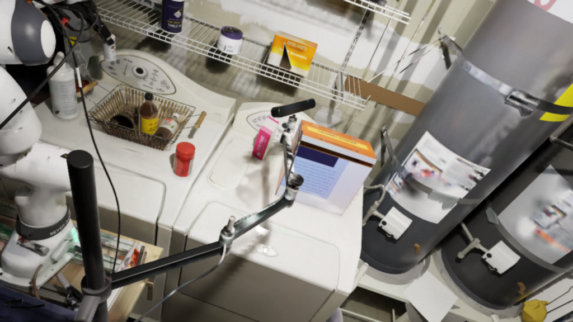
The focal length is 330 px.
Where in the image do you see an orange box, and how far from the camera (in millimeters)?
(295, 57), 1358 millimeters

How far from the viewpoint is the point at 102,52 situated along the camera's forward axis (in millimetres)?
1514

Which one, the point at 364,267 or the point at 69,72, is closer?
the point at 69,72

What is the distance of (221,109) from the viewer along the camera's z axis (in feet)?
4.95

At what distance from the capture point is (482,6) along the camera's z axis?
4.624 ft

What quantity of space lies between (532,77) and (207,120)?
1.26 metres

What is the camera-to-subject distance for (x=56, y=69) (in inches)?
21.93

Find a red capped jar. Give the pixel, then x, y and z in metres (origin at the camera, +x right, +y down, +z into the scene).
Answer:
(183, 165), at (-0.372, 0.017, 1.176)

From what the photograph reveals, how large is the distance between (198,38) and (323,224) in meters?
1.12

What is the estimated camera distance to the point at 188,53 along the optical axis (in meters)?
1.72

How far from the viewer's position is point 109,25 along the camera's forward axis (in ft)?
5.51

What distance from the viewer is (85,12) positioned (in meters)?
1.03

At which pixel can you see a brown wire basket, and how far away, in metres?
(91, 85), 1.246 metres

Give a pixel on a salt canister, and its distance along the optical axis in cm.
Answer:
(168, 24), 133.7 cm

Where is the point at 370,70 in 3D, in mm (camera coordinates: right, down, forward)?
(425, -459, 1647)

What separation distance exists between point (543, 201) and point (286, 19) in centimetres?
143.7

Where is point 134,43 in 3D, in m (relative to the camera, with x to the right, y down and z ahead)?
(-0.801, -0.618, 1.722)

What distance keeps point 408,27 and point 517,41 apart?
0.53 meters

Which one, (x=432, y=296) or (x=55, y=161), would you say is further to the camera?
(x=432, y=296)

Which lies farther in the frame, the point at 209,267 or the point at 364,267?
the point at 364,267

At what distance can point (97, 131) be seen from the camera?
126.0 cm
